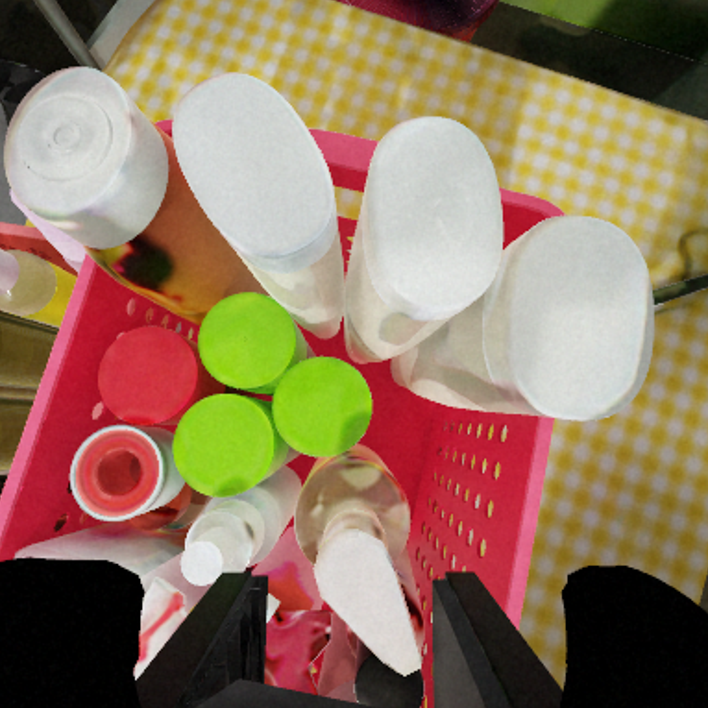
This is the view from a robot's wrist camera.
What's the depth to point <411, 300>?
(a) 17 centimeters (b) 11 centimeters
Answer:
(b)
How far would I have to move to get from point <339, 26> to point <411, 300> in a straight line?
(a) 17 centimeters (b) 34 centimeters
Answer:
(b)
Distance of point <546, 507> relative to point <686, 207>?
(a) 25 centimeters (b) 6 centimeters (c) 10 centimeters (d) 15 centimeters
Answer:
(a)
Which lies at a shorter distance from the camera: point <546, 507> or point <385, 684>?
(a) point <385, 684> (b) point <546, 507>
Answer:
(a)
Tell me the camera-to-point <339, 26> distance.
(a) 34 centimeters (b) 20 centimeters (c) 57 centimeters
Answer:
(a)
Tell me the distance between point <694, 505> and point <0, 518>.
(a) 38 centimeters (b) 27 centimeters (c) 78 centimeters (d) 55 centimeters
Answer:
(a)
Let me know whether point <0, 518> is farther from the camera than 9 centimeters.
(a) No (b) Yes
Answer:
(b)
